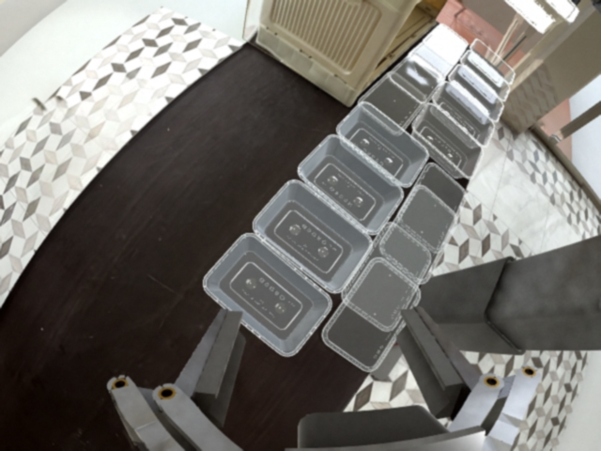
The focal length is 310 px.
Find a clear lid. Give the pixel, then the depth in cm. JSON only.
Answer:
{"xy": [392, 291], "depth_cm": 50.5}

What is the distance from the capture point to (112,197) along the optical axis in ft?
1.54

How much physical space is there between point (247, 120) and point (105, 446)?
646 mm

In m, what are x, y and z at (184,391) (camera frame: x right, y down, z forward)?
(-0.040, 0.057, 0.091)

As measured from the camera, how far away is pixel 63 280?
414 mm

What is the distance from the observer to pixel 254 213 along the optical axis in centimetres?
50.8

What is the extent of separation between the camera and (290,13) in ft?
1.59

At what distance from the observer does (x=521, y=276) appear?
1.509ft

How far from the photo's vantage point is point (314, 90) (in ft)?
1.98

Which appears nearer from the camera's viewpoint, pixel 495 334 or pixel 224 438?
pixel 224 438

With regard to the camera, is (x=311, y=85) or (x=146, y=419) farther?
(x=311, y=85)

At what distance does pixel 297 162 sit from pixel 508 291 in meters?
0.46

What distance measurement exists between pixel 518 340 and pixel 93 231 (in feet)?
2.63

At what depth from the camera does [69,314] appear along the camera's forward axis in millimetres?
402

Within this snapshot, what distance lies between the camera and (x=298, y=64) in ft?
1.92

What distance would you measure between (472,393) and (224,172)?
500 millimetres

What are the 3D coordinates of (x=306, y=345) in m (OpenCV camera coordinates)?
(0.010, 0.190, 0.464)
